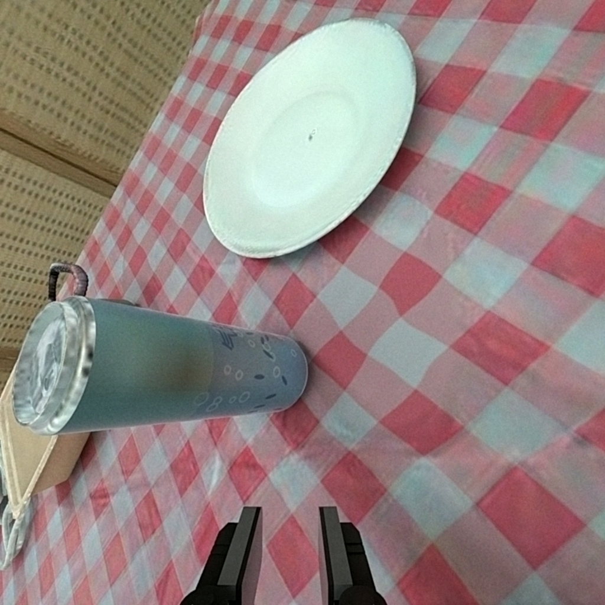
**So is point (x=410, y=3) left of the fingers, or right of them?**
right

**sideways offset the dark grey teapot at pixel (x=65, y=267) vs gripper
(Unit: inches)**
left 9.1 in

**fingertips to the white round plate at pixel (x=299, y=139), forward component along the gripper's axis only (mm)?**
roughly 158 mm

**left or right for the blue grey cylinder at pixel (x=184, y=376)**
left

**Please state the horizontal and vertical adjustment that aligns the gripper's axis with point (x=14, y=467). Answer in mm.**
left 322 mm and down 95 mm

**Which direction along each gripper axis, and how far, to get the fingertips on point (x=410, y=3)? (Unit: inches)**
right 3.5 in, up 12.7 in and forward 5.2 in

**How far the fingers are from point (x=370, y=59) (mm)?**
roughly 303 mm

